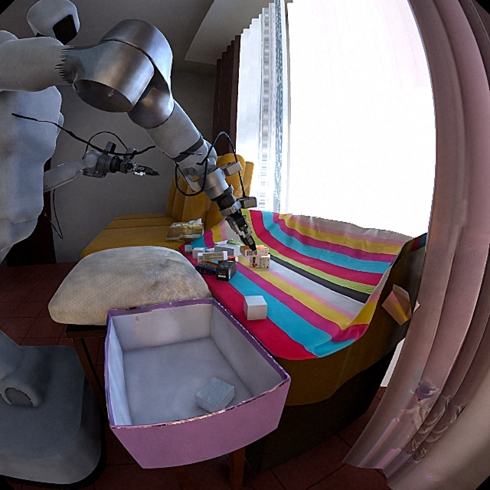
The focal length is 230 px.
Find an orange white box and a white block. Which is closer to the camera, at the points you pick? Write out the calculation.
Orange white box: pixel (243, 249), depth ≈ 64.9 cm
White block: pixel (220, 391), depth ≈ 34.2 cm
Compare the depths: 34.2 < 64.9
Answer: white block
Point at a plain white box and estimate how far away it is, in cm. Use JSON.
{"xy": [253, 304], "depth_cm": 44.6}
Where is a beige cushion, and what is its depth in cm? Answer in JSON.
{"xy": [107, 271], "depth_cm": 49.6}
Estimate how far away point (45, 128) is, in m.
0.374
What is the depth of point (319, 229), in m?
1.022
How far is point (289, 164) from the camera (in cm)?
161.1
